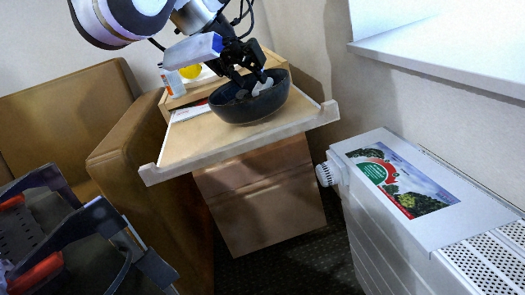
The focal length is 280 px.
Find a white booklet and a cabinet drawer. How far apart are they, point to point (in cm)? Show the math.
White booklet: at (202, 107), depth ≈ 78.2 cm
Cabinet drawer: at (269, 204), depth ≈ 100.8 cm
Difference across the image ≈ 36.5 cm
Depth difference = 100.8 - 78.2 = 22.6 cm
Distance = √(difference across the image² + depth difference²) = √(36.5² + 22.6²) = 42.9 cm
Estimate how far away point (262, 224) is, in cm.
104.3
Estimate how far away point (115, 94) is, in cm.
116.2
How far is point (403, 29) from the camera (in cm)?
58.2
